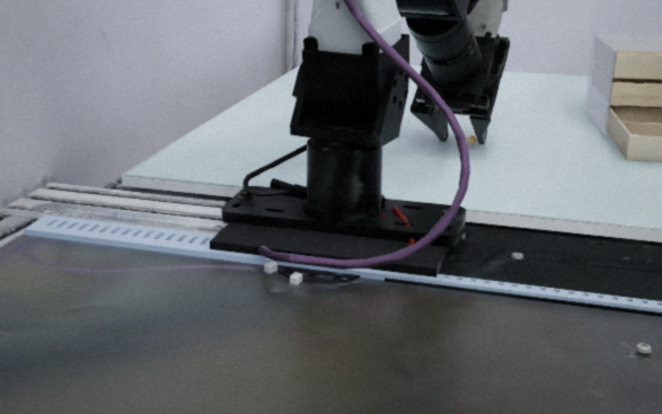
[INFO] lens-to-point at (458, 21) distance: 31.7 inches
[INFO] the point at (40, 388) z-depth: 19.0 inches
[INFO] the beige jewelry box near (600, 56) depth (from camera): 42.1 inches
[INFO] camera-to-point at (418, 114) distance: 36.8 inches
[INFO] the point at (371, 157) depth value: 26.5 inches
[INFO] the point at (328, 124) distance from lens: 27.1 inches
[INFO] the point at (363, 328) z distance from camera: 22.0 inches
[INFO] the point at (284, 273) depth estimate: 24.9 inches
